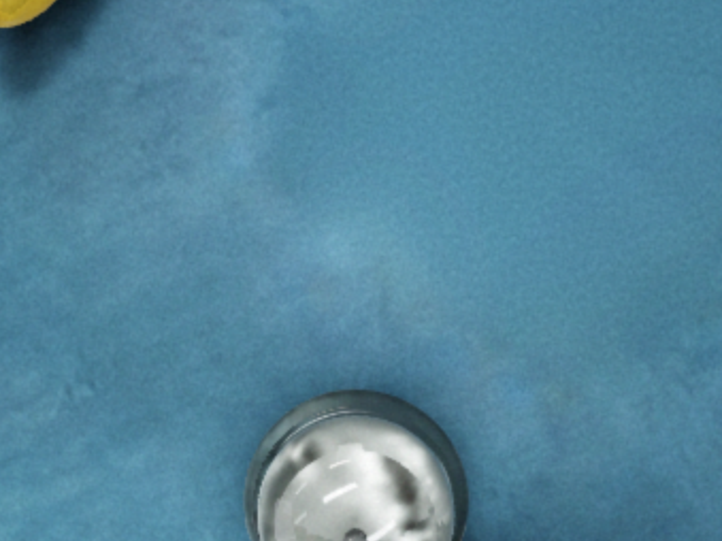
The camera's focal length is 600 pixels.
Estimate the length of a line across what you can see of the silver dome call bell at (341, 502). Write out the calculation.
Physical size ≈ 7.9 cm
Edges: (243, 502), (468, 502)
Apparent size = 468 - 243 = 225 px
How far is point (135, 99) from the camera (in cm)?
21.4
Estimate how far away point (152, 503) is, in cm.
22.2
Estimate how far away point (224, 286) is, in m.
0.217
